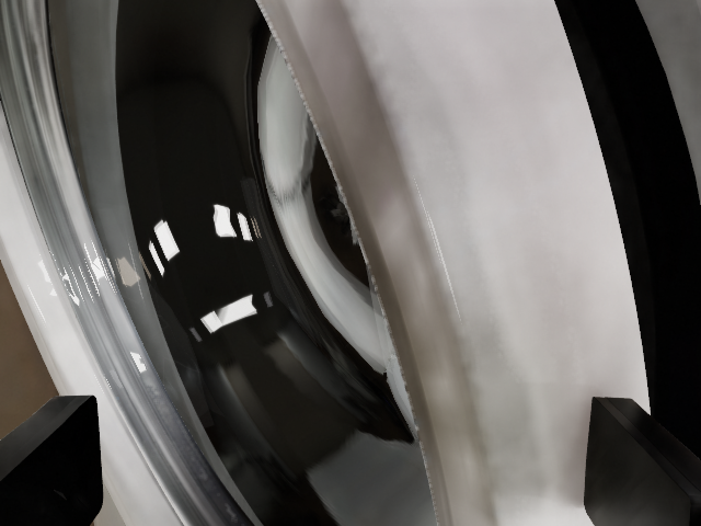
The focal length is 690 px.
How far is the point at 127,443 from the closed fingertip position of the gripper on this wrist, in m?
0.385

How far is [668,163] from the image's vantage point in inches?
7.12

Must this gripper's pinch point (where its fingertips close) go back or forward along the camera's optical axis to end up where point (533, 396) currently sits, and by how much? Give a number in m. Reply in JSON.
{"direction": "back", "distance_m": 0.023}

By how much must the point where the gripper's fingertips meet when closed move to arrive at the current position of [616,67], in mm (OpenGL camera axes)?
(71, 83, -47)

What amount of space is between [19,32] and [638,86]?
35.0cm

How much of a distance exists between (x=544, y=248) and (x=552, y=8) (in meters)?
0.040

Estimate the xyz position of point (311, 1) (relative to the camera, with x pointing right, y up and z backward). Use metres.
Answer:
(-0.006, 0.040, -0.106)

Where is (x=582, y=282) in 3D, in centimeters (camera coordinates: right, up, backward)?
(3.9, -0.3, -11.7)

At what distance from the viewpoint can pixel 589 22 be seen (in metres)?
0.185

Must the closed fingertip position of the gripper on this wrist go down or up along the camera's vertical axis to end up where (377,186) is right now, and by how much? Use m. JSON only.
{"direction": "up", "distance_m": 0.043}

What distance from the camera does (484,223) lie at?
106 mm

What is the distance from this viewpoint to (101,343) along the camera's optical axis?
0.490 meters

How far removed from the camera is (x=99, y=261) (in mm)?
485

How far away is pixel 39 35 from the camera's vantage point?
399mm

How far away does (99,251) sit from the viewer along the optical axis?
484mm

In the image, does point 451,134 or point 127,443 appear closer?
point 451,134

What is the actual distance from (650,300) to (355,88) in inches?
5.01

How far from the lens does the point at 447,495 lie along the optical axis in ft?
0.425

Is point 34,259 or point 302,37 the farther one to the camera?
point 34,259

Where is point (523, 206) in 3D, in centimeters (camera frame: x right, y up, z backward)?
(2.7, 0.9, -11.0)

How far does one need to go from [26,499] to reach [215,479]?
1.248 ft

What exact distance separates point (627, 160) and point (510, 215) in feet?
0.314

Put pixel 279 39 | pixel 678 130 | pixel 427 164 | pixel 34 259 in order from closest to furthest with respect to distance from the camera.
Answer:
1. pixel 427 164
2. pixel 279 39
3. pixel 678 130
4. pixel 34 259

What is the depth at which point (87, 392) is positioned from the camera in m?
0.484

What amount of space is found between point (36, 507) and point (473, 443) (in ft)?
0.217

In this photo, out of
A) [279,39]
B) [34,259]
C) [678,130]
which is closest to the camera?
[279,39]

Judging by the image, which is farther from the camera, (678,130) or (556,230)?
(678,130)
